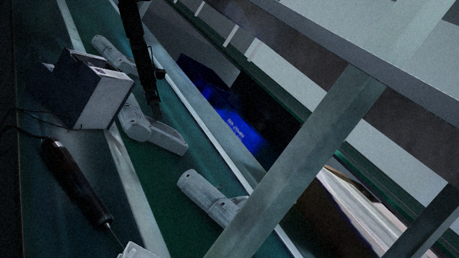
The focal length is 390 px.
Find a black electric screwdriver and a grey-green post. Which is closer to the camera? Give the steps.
Black electric screwdriver: pixel (75, 179), depth ≈ 68.9 cm
Grey-green post: pixel (244, 243), depth ≈ 54.3 cm
Compare the depths: 54.3 < 68.9
Closer: grey-green post
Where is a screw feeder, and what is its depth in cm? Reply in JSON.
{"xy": [73, 101], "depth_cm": 87.0}
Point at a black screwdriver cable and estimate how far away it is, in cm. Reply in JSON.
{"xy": [18, 128], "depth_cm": 76.0}
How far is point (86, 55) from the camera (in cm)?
92.3
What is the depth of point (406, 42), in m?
0.46
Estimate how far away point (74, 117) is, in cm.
86.9
